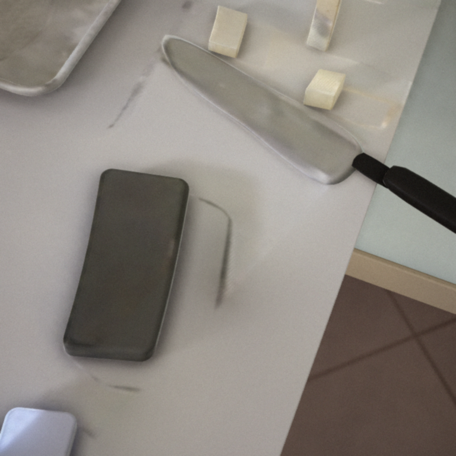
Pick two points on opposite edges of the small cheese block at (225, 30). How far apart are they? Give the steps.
Physical span ≈ 2.7 cm
Edges: (213, 27), (242, 36)
Apparent span = √((242 - 213)² + (36 - 27)²) = 30 px
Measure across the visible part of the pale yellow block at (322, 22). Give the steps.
Physical span ≈ 2.0 cm
Edges: (312, 20), (334, 26)
Apparent span = √((334 - 312)² + (26 - 20)²) = 23 px
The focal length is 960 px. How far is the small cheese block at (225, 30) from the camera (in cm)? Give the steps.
Distance from the camera = focal length · physical span / apparent span = 960 · 2.7 / 30 = 86.4 cm
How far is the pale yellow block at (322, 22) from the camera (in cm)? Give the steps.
Distance from the camera = focal length · physical span / apparent span = 960 · 2.0 / 23 = 83.5 cm
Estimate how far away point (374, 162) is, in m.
0.80
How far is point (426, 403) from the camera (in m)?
1.51
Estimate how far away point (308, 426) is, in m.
1.47
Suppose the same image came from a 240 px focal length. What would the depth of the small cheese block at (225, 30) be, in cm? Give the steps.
Distance from the camera = focal length · physical span / apparent span = 240 · 2.7 / 30 = 21.6 cm
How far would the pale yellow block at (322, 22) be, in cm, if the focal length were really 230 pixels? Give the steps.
Distance from the camera = focal length · physical span / apparent span = 230 · 2.0 / 23 = 20.0 cm
